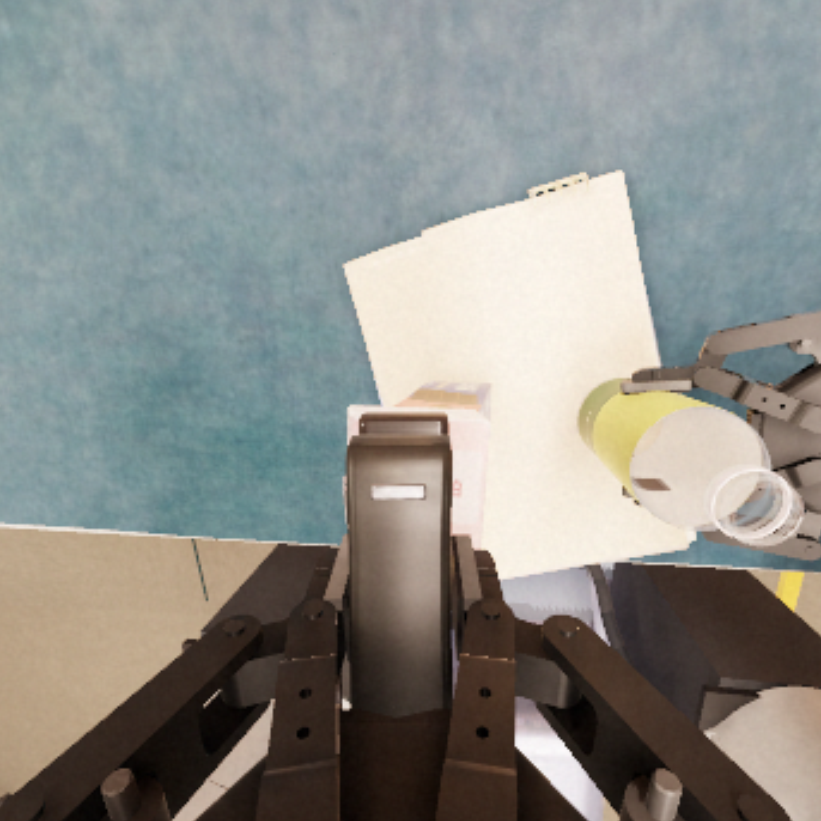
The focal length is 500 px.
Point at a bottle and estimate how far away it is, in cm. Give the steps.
Position in the image: (673, 475)
Edges: (670, 523), (710, 404)
Apparent span = sqrt((710 - 670)^2 + (523 - 404)^2) = 126 px
Real span ≈ 6.0 cm
Depth = focal length * real span / apparent span = 500 * 6.0 / 126 = 23.8 cm
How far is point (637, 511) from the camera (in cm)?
41.3
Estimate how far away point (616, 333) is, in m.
0.38
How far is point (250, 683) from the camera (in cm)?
12.2
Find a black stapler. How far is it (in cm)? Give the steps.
Position in the image: (386, 573)
Edges: (349, 565), (451, 564)
Apparent span = sqrt((451 - 349)^2 + (565 - 564)^2) = 102 px
Real span ≈ 2.6 cm
Depth = focal length * real span / apparent span = 500 * 2.6 / 102 = 12.7 cm
